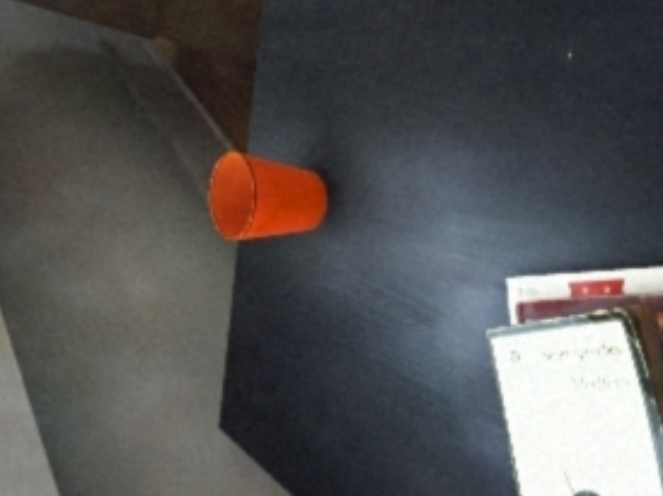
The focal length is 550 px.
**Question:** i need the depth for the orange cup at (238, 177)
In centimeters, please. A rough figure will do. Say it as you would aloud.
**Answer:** Fifty-five centimetres.

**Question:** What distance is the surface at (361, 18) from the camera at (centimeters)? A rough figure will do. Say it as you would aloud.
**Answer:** Fifty centimetres.

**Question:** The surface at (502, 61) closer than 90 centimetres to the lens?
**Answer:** Yes.

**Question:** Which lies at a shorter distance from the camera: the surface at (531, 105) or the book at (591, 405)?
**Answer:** The book at (591, 405).

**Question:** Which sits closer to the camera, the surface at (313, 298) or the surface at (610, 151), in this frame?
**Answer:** The surface at (610, 151).

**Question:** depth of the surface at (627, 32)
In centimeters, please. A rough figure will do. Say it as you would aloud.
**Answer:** Thirty centimetres.

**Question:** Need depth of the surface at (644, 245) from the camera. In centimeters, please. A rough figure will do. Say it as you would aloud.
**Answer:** Thirty centimetres.

